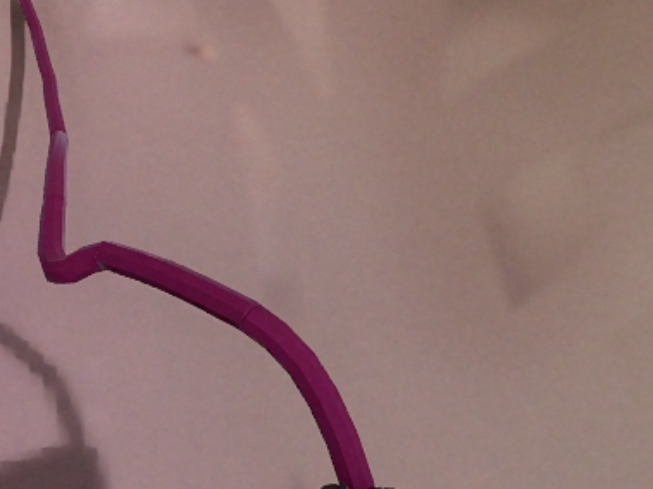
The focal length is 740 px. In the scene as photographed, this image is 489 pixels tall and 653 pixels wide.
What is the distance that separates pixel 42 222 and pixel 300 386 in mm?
58

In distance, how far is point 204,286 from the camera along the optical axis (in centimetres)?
10.4

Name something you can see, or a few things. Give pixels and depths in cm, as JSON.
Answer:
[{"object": "dark magenta bent strand", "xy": [338, 417], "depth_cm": 9.7}]

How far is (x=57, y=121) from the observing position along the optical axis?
160 mm

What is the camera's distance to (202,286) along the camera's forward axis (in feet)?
0.34

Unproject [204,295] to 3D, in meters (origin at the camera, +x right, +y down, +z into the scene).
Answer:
(-0.017, 0.007, 0.104)

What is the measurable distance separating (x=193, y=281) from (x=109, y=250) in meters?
0.02

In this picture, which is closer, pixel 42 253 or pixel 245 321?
pixel 245 321

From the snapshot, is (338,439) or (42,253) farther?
(42,253)

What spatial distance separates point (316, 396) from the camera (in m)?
0.10

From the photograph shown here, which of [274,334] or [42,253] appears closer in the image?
[274,334]

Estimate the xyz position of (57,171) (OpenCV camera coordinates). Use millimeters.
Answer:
(-51, -14, 142)

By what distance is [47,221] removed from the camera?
127 millimetres

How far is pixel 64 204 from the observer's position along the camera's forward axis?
0.13 metres

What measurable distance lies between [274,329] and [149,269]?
2.2 centimetres

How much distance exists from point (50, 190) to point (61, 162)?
1.2cm

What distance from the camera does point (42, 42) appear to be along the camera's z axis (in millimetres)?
190

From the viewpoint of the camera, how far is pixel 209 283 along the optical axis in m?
0.10
